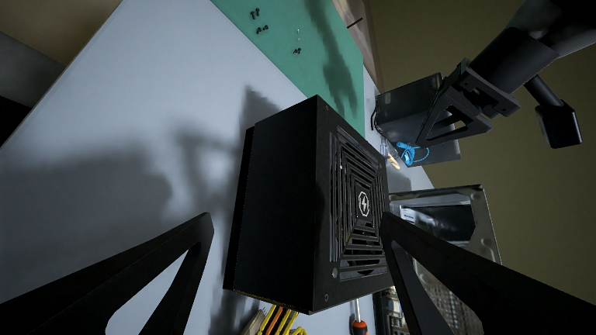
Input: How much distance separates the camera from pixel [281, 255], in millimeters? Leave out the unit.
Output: 137
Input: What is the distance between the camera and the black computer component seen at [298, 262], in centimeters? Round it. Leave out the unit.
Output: 13
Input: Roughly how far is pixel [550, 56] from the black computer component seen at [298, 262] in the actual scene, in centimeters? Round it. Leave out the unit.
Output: 30
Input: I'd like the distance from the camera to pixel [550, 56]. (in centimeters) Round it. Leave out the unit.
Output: 20
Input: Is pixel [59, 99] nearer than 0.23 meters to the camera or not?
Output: Yes.
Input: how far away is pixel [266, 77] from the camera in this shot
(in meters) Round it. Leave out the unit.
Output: 0.25
